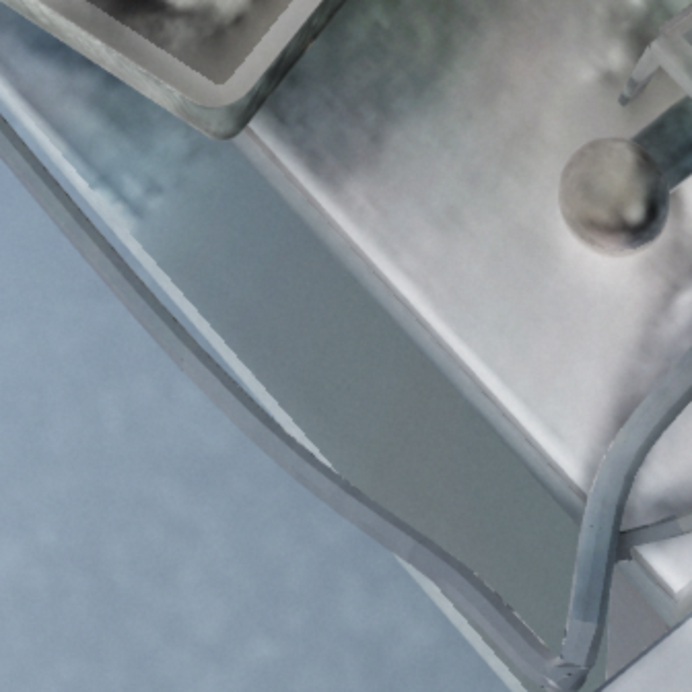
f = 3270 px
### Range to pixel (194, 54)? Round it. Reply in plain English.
1.4 m.

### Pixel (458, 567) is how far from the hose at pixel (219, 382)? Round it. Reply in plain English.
About 0.2 m, straight-line.

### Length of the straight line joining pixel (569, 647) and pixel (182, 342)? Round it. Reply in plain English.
Close to 0.4 m.

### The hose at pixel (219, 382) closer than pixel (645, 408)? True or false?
False.

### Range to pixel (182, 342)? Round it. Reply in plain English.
About 1.6 m from the camera.

